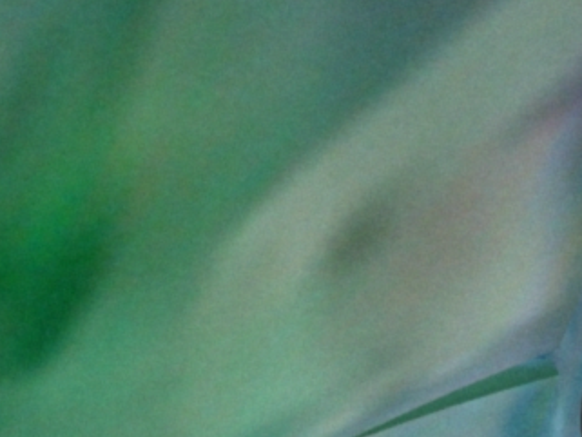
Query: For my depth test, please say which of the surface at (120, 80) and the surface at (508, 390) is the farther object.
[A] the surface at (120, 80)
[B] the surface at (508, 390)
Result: B
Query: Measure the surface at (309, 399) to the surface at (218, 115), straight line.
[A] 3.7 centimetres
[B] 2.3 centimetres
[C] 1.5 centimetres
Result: A
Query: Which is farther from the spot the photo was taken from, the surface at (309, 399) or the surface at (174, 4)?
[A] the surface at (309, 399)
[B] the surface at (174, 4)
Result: A
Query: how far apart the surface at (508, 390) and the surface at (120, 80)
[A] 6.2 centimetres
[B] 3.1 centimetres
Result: A
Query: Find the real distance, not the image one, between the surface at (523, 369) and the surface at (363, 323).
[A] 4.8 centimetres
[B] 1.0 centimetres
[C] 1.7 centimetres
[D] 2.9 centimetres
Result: D
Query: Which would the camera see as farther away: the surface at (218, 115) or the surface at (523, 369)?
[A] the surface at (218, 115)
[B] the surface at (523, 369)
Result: B
